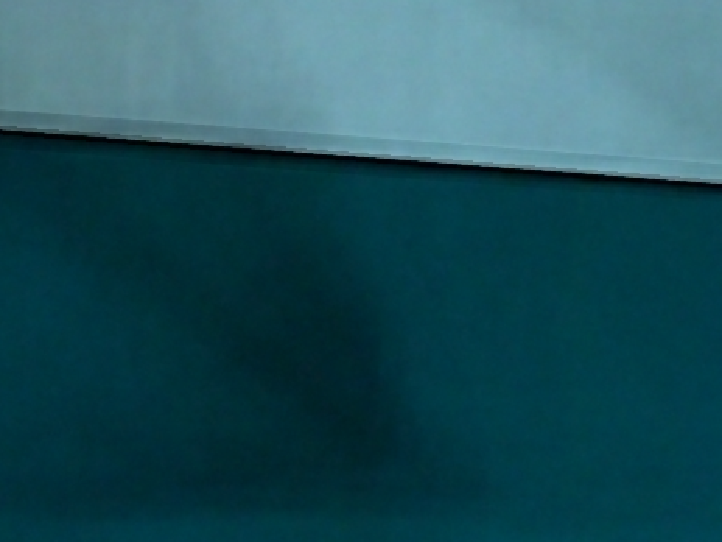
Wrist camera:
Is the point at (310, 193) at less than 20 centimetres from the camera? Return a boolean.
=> true
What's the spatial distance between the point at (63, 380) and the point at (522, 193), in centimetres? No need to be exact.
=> 5
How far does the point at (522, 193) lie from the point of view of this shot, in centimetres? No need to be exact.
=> 11
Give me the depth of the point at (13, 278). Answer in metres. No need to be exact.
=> 0.11
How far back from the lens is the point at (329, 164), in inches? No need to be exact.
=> 4
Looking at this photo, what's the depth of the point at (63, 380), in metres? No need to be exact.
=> 0.11
